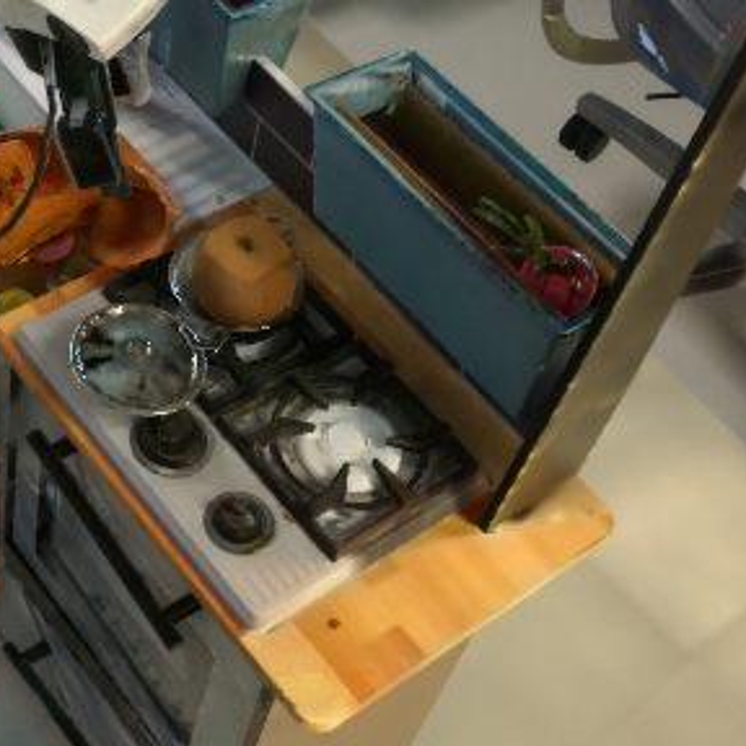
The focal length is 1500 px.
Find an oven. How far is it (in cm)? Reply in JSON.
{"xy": [71, 698], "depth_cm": 143.7}
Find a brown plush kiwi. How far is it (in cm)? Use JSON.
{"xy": [242, 260], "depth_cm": 106.8}
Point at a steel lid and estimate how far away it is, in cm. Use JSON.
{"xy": [135, 356], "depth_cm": 106.4}
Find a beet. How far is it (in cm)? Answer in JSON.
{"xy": [555, 278], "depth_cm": 98.8}
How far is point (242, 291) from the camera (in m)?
1.063
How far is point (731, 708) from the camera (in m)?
1.653
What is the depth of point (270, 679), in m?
0.986
